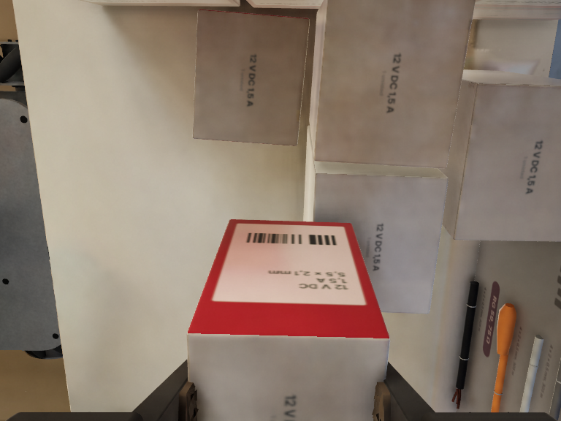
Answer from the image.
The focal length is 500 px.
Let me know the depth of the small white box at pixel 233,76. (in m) About 0.253 m from the camera.
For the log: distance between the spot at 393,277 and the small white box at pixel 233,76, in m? ~0.130 m
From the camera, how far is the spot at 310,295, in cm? It's roughly 16.1 cm from the lens.
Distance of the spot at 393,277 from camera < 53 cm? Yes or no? yes
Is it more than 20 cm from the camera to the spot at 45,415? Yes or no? no
